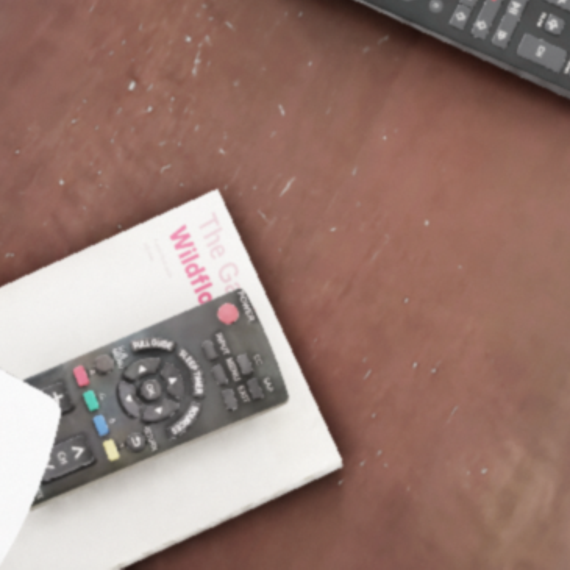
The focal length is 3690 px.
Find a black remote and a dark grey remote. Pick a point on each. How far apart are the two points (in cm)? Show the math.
Black remote: at (186, 358), depth ≈ 145.3 cm
Dark grey remote: at (484, 0), depth ≈ 149.8 cm
Offset across the image ≈ 18.6 cm
Depth offset = 149.8 - 145.3 = 4.5 cm
Distance = √(offset across the image² + depth offset²) = √(18.6² + 4.5²) = 19.1 cm
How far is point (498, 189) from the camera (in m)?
1.50
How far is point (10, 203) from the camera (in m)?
1.51
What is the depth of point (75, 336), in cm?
148.3
